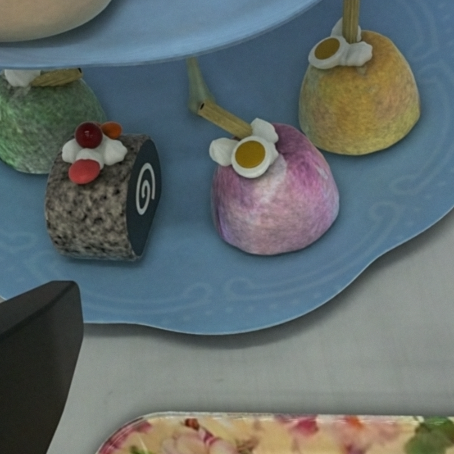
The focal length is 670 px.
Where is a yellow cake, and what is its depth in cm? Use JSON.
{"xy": [347, 81], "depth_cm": 27.8}
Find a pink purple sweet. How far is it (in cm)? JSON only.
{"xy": [288, 193], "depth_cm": 25.6}
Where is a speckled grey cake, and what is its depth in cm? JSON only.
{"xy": [119, 217], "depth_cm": 25.2}
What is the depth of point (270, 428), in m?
0.227
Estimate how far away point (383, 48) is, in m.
0.283
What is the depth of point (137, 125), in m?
0.328
